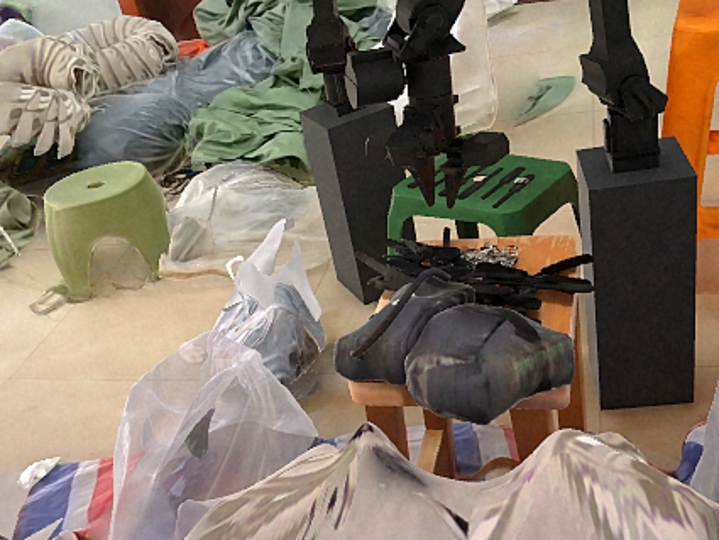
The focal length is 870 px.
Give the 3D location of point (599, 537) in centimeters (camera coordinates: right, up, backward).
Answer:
(19.9, -22.2, -72.4)

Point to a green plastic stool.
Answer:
(141, 203)

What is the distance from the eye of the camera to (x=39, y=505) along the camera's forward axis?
143.2cm

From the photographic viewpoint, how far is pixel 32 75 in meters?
2.681

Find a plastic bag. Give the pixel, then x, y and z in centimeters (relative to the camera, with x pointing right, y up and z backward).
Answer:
(276, 332), at (-14.4, -10.8, -149.6)

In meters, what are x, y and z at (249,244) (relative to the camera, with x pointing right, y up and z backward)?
(-0.263, 0.060, -2.071)

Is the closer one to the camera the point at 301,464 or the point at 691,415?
the point at 301,464

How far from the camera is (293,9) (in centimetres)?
289.9

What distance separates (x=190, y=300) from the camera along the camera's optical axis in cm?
196.4

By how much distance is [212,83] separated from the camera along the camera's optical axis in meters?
2.921

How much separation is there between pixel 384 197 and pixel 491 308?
844 mm

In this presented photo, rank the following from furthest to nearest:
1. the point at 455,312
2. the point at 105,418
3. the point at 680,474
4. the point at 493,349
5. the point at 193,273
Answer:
the point at 193,273, the point at 105,418, the point at 680,474, the point at 455,312, the point at 493,349

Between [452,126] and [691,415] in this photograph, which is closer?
[452,126]

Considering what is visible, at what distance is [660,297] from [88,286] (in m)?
1.315

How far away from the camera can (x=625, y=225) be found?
1231 millimetres

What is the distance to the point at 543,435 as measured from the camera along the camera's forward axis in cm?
91.3

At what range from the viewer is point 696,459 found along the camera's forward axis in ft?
3.911

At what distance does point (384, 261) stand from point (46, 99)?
133.0 cm

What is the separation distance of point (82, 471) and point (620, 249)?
37.81 inches
